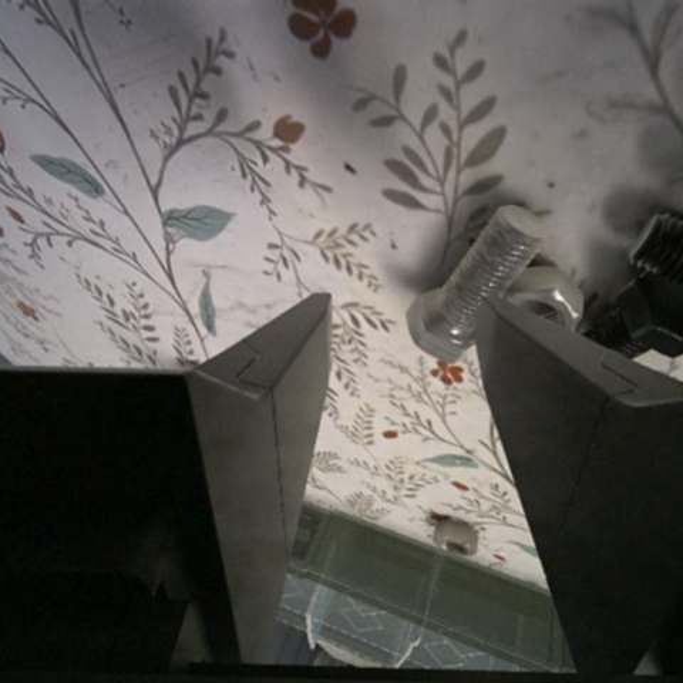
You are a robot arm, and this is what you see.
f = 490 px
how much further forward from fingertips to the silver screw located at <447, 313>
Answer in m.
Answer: 0.032
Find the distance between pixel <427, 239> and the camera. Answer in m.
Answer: 0.154
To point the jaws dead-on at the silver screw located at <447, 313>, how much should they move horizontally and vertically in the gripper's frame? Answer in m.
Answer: right 0.016, down 0.016
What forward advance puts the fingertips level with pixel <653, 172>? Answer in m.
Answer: 0.022
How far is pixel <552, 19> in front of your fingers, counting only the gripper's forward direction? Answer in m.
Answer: 0.023
